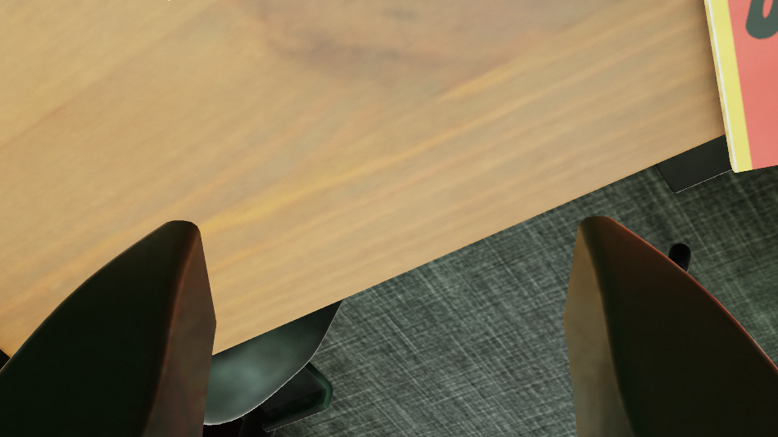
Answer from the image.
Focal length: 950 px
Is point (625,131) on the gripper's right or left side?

right

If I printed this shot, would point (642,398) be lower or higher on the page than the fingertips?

lower

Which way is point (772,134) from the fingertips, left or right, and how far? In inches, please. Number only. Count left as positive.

-3.1

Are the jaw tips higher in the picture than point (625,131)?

no

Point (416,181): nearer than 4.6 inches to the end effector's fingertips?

no

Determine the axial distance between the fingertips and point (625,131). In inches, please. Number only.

4.5

